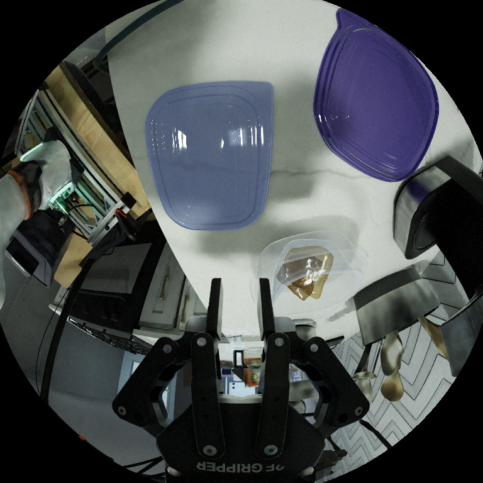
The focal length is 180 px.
fingers to the point at x=394, y=205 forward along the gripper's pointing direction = 10.0cm.
L/R offset from the fingertips to the blue lid seen at x=216, y=161 = 2.4cm left.
the metal utensil holder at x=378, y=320 horizontal side vs hand = Right.
the purple lid seen at x=369, y=92 lateral side vs the fingertips = Right.
fingertips to the blue lid seen at x=216, y=161 along approach axis = 9.8cm.
the point at x=382, y=295 side relative to gripper (left/right) = Right.
fingertip-to-point at x=312, y=226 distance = 13.8cm.
